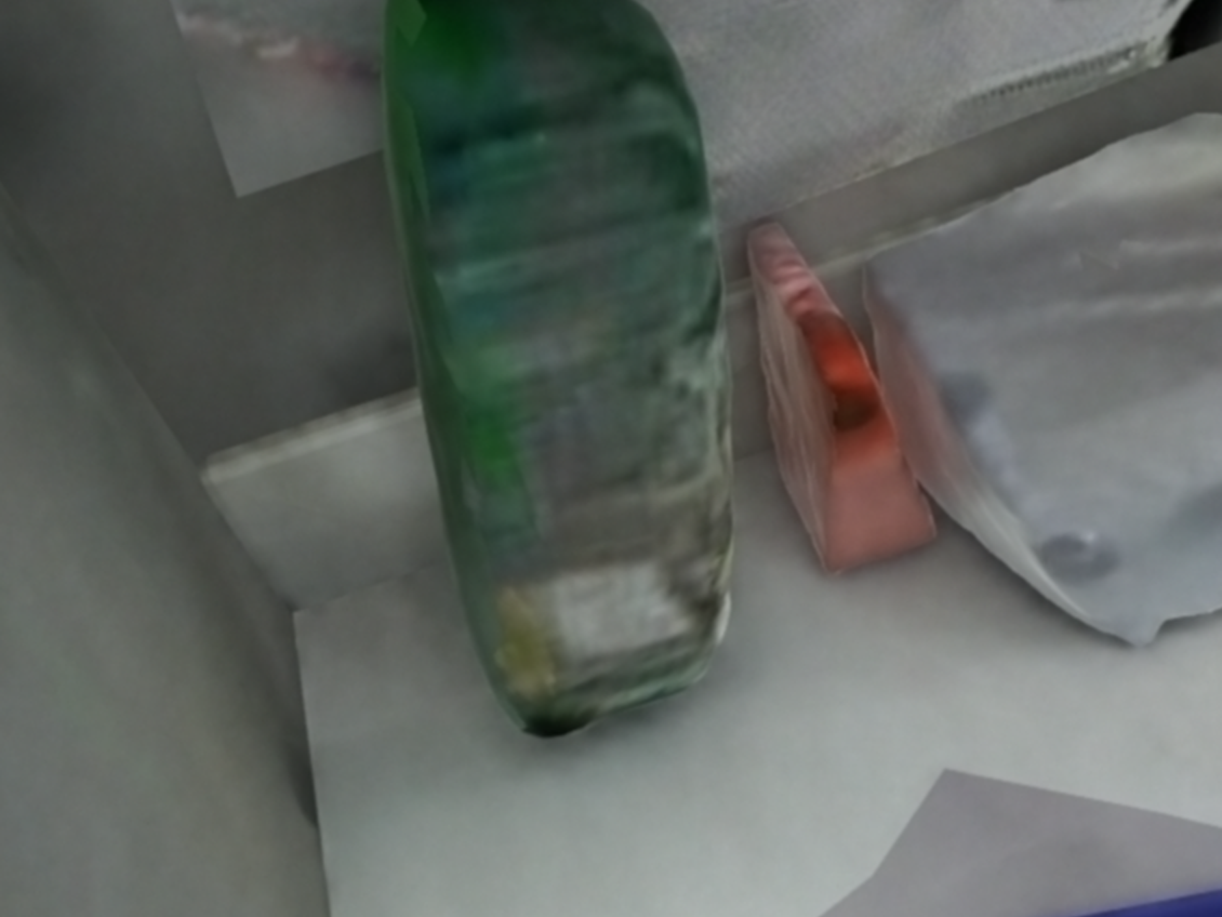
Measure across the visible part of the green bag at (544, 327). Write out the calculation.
Actual size ≈ 11.9 cm
Endpoints: (413, 347), (725, 300)
Apparent size = √((725 − 413)² + (347 − 300)²) = 316 px
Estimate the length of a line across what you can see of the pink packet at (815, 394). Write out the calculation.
Actual size ≈ 15.9 cm
Endpoints: (749, 234), (883, 557)
Apparent size = √((883 − 749)² + (557 − 234)²) = 350 px
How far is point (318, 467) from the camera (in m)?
0.610
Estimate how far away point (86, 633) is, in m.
0.420
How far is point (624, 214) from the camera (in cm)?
45.5
